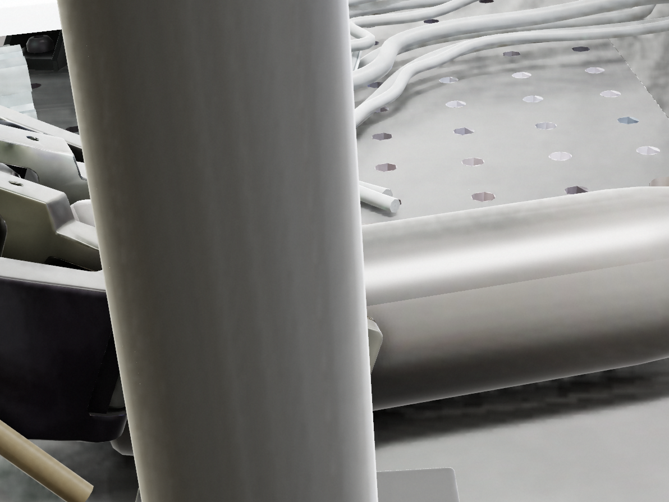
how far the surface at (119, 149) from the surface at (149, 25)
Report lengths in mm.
About 14 millimeters.
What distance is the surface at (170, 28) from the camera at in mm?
Approximately 111 millimeters.
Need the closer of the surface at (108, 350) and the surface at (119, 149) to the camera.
It's the surface at (119, 149).
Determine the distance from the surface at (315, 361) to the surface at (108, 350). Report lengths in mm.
It comes to 70 millimeters.
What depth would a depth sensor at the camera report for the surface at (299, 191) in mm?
Approximately 121 millimeters.
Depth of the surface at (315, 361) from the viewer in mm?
Depth: 130 millimeters.
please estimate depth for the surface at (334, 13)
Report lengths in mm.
The camera is 119 millimeters from the surface at (334, 13).
